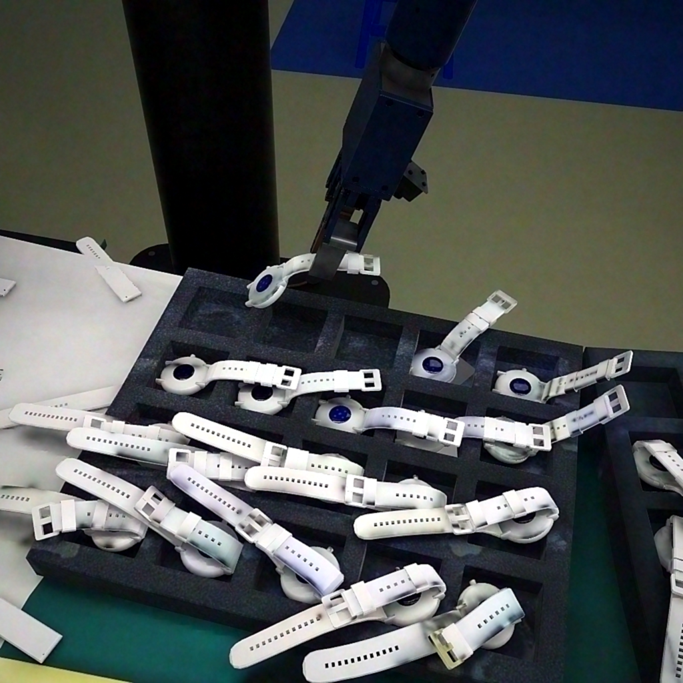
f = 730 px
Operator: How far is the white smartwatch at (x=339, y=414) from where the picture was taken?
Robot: Approx. 25.5 inches.
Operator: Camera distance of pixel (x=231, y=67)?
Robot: Approx. 31.1 inches.
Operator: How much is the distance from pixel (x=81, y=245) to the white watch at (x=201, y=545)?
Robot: Approx. 16.6 inches.
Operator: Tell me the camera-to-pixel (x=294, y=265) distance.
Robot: Approx. 25.8 inches.
